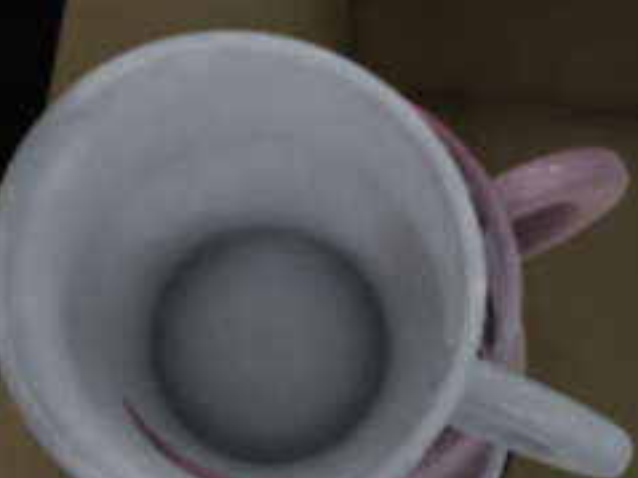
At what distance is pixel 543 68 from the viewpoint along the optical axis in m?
0.453

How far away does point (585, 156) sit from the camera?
257 millimetres

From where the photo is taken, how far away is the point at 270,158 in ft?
0.824

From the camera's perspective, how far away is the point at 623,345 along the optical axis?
46.2 centimetres

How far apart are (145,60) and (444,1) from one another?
8.56 inches

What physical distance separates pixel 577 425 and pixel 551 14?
0.743 feet

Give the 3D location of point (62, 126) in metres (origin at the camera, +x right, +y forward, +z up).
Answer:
(-0.033, 0.211, 0.014)

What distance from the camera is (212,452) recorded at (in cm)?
26.1

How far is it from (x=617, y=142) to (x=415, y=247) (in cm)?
24.6

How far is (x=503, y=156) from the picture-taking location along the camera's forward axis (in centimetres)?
48.0

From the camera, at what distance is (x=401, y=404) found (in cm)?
24.8

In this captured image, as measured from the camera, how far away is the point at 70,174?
22.4 cm

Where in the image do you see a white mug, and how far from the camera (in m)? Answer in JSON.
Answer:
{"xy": [302, 281], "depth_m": 0.268}

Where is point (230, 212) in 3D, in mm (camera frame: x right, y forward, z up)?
(-14, 265, 4)
